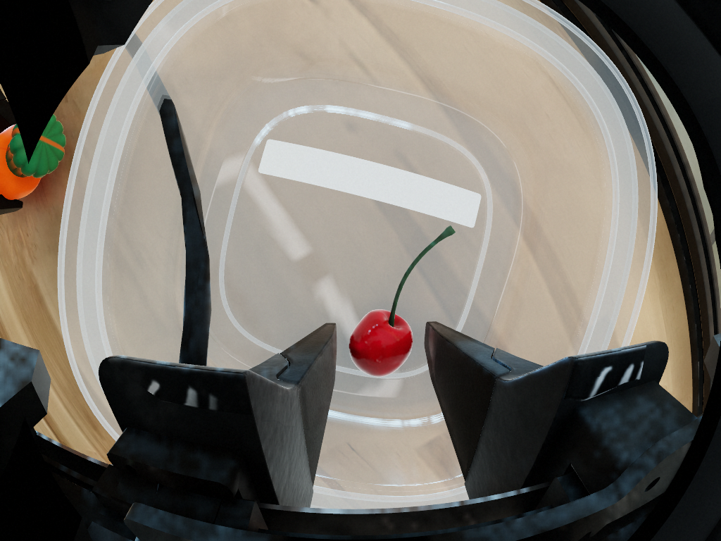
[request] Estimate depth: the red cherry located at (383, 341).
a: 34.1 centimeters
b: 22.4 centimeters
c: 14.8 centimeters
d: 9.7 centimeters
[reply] d
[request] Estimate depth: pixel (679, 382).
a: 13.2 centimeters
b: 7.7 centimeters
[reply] a
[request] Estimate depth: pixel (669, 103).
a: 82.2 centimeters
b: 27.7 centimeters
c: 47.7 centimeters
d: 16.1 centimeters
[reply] a
